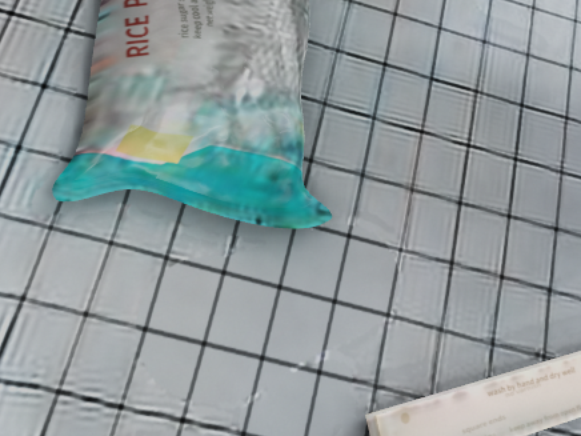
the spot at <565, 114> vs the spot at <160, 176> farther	The spot at <565, 114>
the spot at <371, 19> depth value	49 cm
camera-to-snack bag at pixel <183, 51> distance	42 cm
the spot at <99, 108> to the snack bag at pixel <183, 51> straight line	7 cm
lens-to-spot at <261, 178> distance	41 cm
